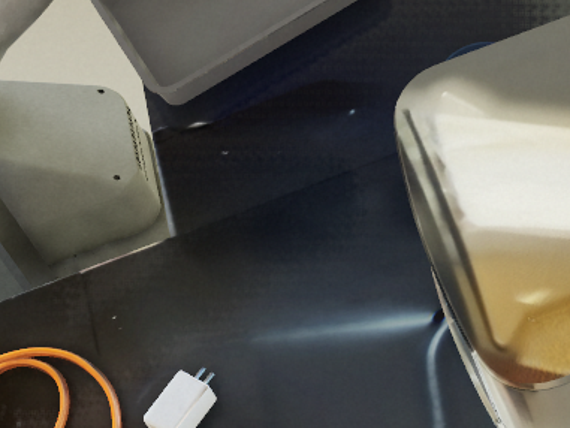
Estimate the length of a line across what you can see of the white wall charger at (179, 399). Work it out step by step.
Real size ≈ 4.6 cm
Opposite edges: (166, 389), (203, 416)
Apparent size = sqrt((203 - 166)^2 + (416 - 389)^2) = 46 px
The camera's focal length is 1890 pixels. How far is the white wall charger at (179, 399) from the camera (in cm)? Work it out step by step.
Distance from the camera = focal length * real size / apparent size = 1890 * 4.6 / 46 = 189.0 cm
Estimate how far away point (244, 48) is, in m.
2.110
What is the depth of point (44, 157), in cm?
286.0
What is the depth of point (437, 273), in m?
1.481
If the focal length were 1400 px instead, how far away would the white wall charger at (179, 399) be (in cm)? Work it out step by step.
Distance from the camera = focal length * real size / apparent size = 1400 * 4.6 / 46 = 140.0 cm
